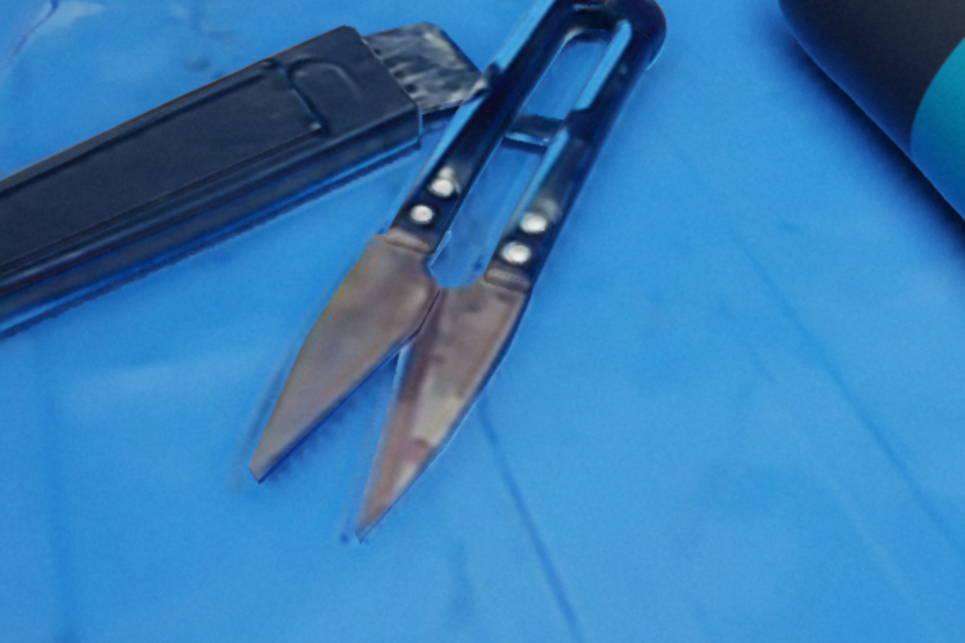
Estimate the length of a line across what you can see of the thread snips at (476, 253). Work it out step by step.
True size ≈ 2.4 cm
Opposite edges: (402, 204), (533, 290)
Size in the image = √((533 − 402)² + (290 − 204)²) = 157 px
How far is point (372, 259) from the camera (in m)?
0.13
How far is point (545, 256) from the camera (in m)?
0.14
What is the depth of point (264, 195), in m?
0.14
